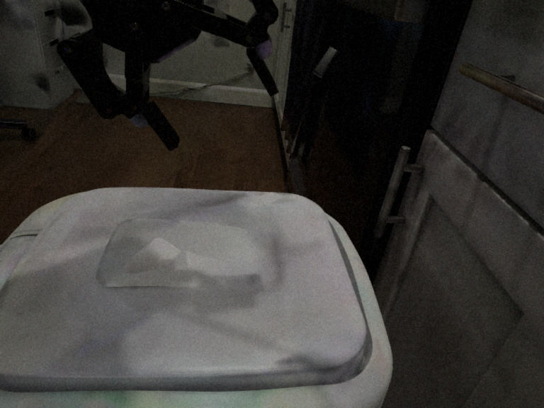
### The spot at pixel (x=296, y=208) and the spot at pixel (x=87, y=337): which one is nearer to the camera?
The spot at pixel (x=87, y=337).

### distance from camera to the spot at pixel (x=61, y=392)?
274 millimetres.

### Quick one: depth of the spot at pixel (x=204, y=246)?
398 millimetres.

